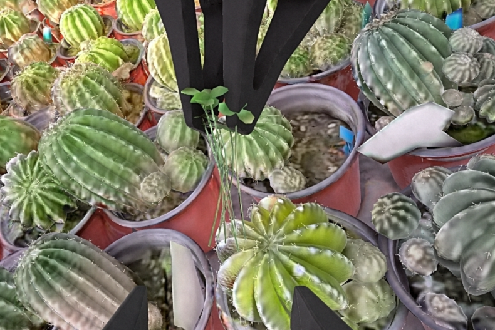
Would you say the white label at (x=421, y=117) is left or right of the gripper?
A) right
B) left
Answer: A)
Would you say the spot at pixel (x=125, y=144) is left or right of the gripper?
A) right
B) left
Answer: B)
Along the approach axis only, how far from the fingertips to the clover weed at (x=202, y=96)?
A) 5.2 cm
B) 10.0 cm
Answer: A)
distance left right from fingers to the clover weed at (x=202, y=96)?
Answer: Left by 0.4 cm.
From the end effector's own viewpoint, up or down to point at the clover weed at (x=202, y=96)?
A) down
B) up
Answer: B)
